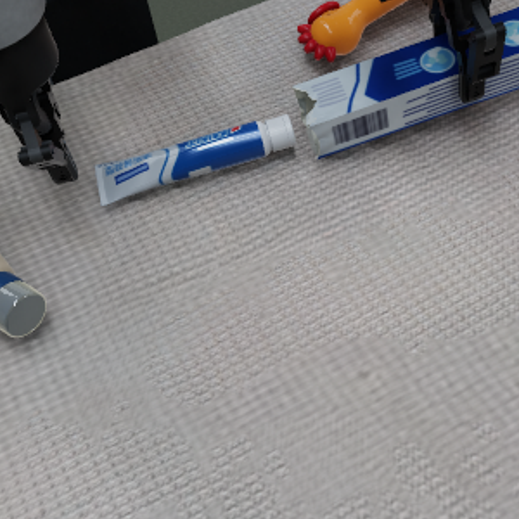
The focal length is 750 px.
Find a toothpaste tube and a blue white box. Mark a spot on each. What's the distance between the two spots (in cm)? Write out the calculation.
Toothpaste tube: at (115, 182), depth ≈ 67.9 cm
Blue white box: at (326, 111), depth ≈ 66.2 cm
Offset in the image plane ≈ 20.1 cm
Depth offset = 67.9 - 66.2 = 1.7 cm
Distance = √(offset in the image plane² + depth offset²) = √(20.1² + 1.7²) = 20.2 cm
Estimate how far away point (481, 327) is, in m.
0.604
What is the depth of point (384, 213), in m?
0.668
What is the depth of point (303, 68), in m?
0.766
